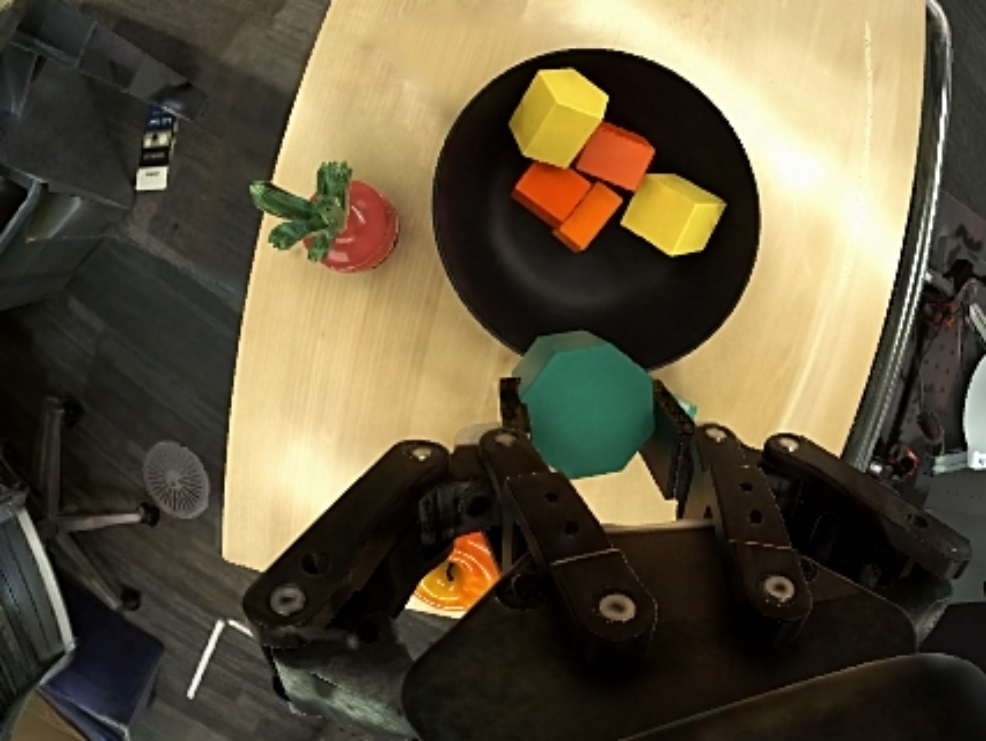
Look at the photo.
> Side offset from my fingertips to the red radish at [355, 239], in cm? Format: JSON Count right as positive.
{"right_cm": -9.2}
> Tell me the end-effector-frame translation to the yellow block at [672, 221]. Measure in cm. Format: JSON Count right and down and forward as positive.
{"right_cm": 7.2, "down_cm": -5.1, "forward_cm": 12.0}
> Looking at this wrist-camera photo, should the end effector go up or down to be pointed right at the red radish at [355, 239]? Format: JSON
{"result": "up"}
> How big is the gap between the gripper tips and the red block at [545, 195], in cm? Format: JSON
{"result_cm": 14.7}
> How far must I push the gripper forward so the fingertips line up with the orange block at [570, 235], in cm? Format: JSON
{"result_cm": 13.5}
